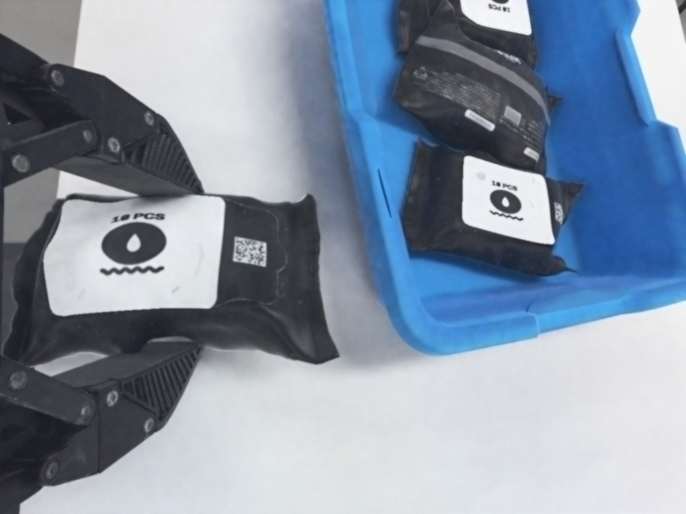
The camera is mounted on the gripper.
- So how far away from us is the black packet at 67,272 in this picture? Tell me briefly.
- Somewhere near 149 millimeters.
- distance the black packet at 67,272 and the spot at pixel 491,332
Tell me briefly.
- Looks like 181 millimeters.
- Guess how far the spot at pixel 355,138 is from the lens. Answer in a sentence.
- It's about 189 millimeters away.
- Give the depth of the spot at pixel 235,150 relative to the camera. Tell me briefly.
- Depth: 244 millimeters.
